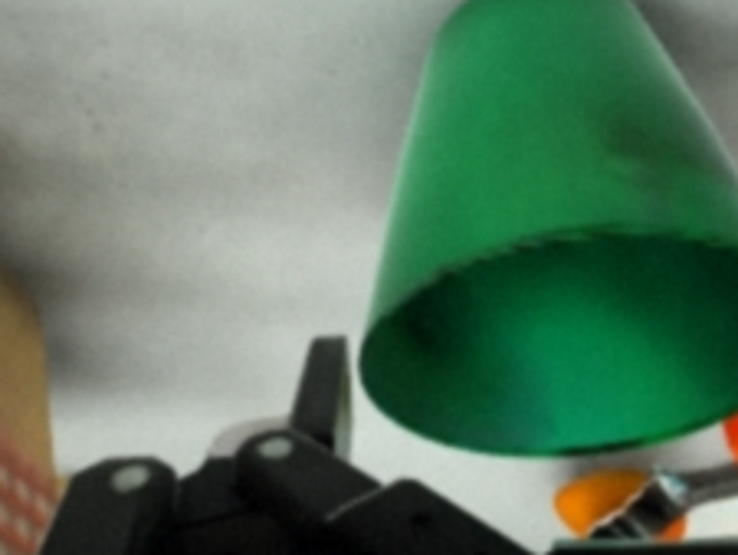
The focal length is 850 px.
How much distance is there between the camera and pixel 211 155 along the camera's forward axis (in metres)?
0.223

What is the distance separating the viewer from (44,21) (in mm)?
189

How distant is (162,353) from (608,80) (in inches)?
8.17

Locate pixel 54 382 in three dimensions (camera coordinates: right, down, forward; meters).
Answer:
(-0.119, 0.040, 0.325)

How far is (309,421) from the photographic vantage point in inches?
5.01

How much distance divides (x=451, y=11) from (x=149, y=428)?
0.779 feet

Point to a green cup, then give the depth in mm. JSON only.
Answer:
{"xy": [529, 270], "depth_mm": 202}

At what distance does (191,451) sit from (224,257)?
0.147 metres

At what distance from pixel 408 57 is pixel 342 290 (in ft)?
0.318

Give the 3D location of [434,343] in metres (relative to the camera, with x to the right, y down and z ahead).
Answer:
(0.014, 0.014, 0.184)

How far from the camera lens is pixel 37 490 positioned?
244 millimetres

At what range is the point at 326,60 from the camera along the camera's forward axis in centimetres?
19.7

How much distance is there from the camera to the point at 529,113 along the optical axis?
0.141 meters

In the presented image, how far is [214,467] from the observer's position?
0.399 feet

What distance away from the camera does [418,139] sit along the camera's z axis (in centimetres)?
16.1
